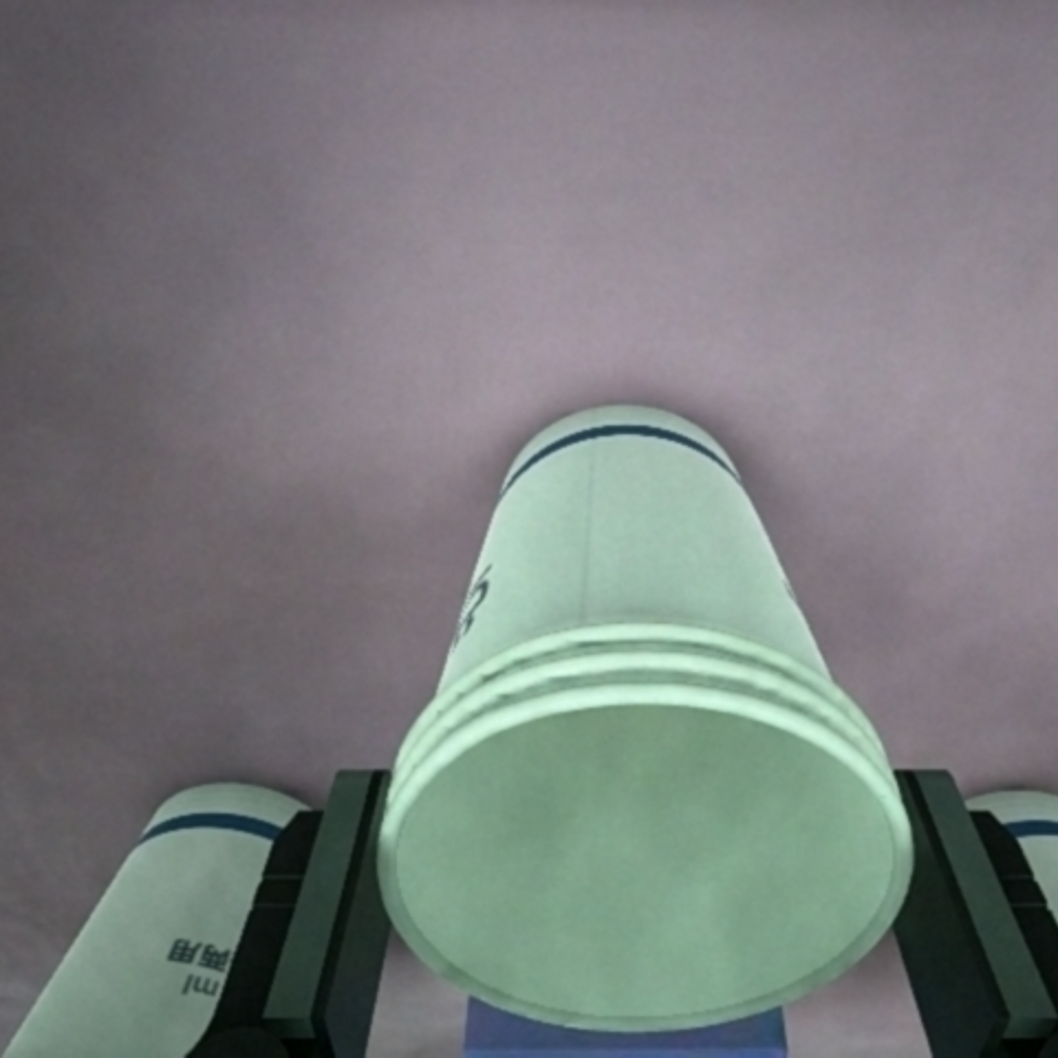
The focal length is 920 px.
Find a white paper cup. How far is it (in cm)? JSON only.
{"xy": [558, 814], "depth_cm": 17.0}
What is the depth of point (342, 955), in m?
0.105
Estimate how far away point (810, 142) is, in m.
0.164
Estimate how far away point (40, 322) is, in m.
0.183
